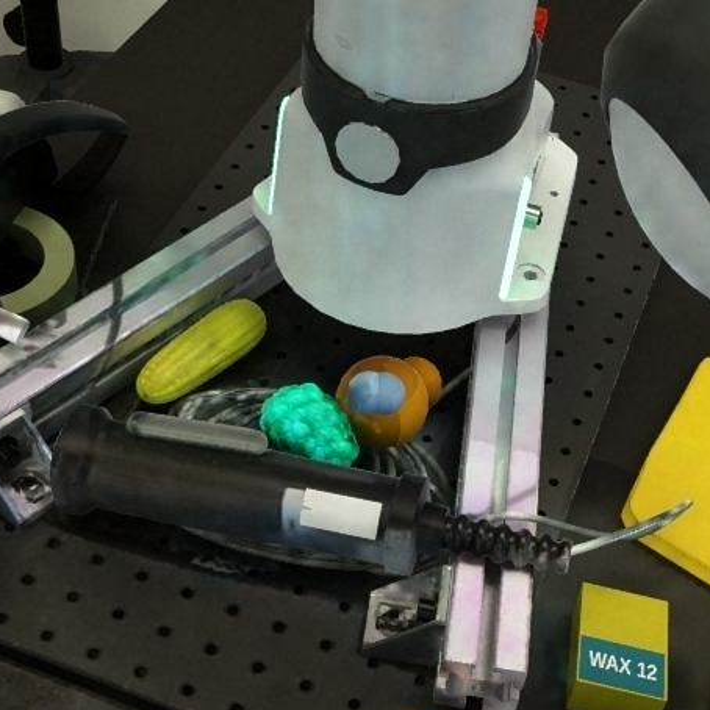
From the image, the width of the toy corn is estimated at 3 centimeters.
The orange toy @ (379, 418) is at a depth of 72 centimeters.
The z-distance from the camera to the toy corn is 74 centimeters.
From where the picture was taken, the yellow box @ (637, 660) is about 66 centimeters away.
